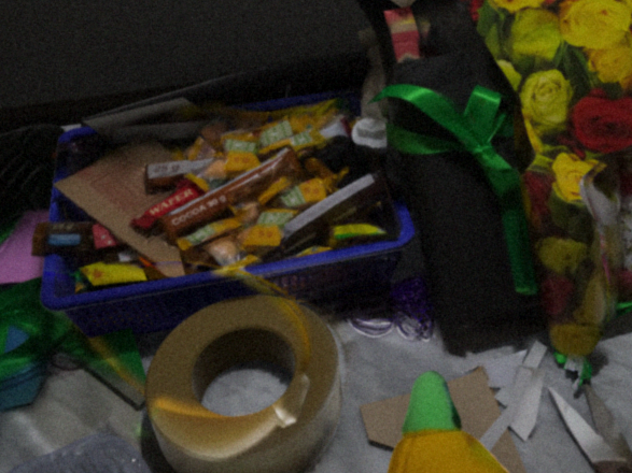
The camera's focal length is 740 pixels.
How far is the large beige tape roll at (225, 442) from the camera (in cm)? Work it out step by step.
Real size ≈ 14.0 cm
Edges: (151, 425), (339, 362)
Apparent size = √((339 - 151)² + (425 - 362)²) = 198 px
Distance = focal length · real size / apparent size = 740 · 14.0 / 198 = 52.3 cm
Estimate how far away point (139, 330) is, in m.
0.640
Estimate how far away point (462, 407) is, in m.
0.580
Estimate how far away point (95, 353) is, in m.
0.620
